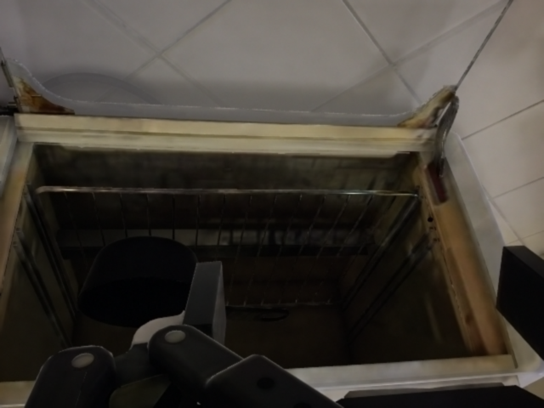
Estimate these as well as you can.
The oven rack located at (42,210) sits 33.2 cm from the camera.
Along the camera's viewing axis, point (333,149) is 36.3 cm out.
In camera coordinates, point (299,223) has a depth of 43.7 cm.
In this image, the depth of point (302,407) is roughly 8.4 cm.
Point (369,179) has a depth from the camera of 39.6 cm.
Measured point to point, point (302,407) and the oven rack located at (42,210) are 29.2 cm apart.
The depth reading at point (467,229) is 33.5 cm.
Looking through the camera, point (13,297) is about 29.2 cm away.
